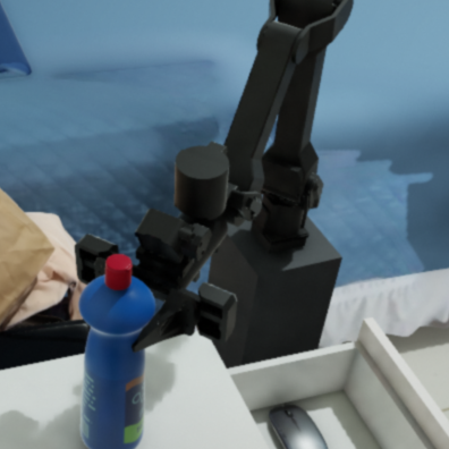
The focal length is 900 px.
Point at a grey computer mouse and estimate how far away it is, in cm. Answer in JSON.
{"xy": [298, 426], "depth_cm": 123.6}
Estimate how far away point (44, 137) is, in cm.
156.0
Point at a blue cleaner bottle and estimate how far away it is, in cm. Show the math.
Pixel: (103, 412)
Edges: (84, 365), (145, 365)
Span in pixels = 145 - 84 = 61 px
True span ~ 6.4 cm
Distance = focal length * true span / span in pixels = 900 * 6.4 / 61 = 94.4 cm
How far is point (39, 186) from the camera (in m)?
1.563
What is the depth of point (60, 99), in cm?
164.3
